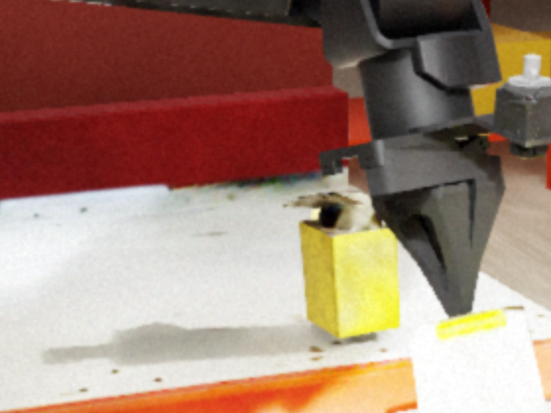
Farther one, the open yellow box at 367,292 or the spot at 266,75? Tell me briefly. The spot at 266,75 is the farther one.
Judging by depth only, is the spot at 172,91 nearer to the viewer than the spot at 524,366? (yes/no) No.
Distance of the spot at 243,63 from the lens? Tell me briefly. 1169mm, roughly.
